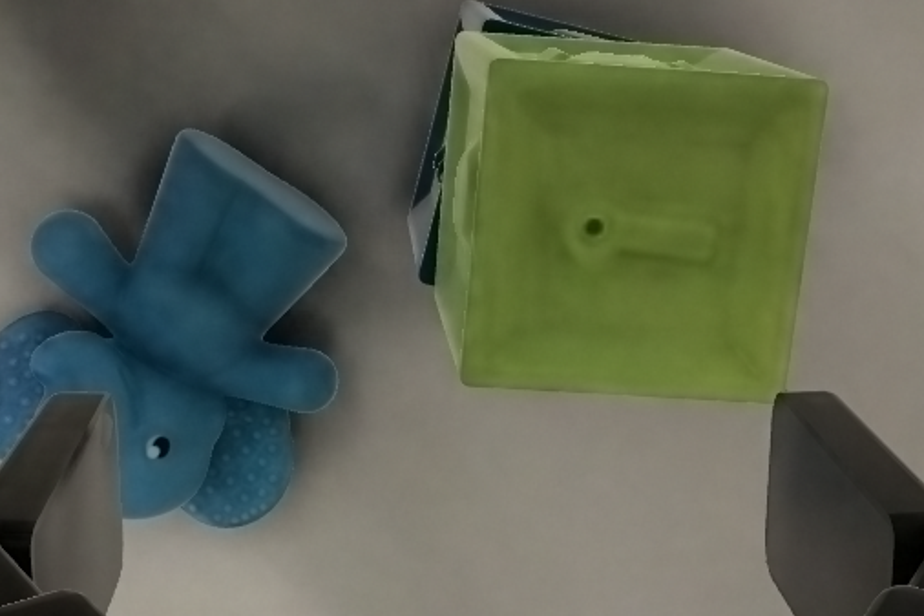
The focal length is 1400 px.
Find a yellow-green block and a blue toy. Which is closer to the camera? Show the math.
Yellow-green block: at (601, 240), depth ≈ 22.3 cm
Blue toy: at (260, 231), depth ≈ 30.2 cm
Comparison: 22.3 < 30.2
Closer: yellow-green block
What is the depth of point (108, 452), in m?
0.150
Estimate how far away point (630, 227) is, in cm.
22.3
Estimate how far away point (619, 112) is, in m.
0.219
